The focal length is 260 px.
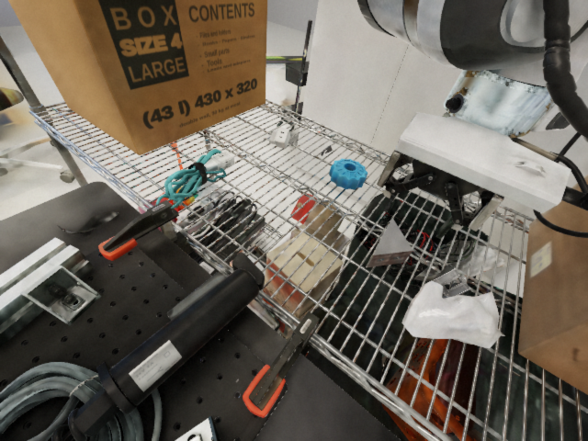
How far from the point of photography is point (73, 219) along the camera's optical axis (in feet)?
1.287

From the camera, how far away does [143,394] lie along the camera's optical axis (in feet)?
0.737

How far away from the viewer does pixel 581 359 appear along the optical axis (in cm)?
31.8

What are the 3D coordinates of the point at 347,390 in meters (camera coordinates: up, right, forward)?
(-0.382, 0.121, 0.578)

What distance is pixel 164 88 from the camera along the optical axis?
546mm

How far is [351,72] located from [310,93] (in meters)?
0.259

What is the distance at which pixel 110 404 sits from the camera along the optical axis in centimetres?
21.3

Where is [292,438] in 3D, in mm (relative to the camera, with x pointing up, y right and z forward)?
(-211, -1, 249)

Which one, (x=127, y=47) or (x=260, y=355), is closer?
(x=260, y=355)

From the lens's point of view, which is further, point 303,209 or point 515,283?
point 515,283

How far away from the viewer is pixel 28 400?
0.740 feet

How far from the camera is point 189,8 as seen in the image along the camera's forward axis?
508 millimetres

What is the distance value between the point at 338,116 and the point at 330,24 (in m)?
0.409

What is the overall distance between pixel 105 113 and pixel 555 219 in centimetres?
92.3

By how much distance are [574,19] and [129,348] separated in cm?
45.3

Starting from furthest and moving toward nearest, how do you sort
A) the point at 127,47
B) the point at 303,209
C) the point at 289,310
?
1. the point at 303,209
2. the point at 289,310
3. the point at 127,47

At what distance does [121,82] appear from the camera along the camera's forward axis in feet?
1.563
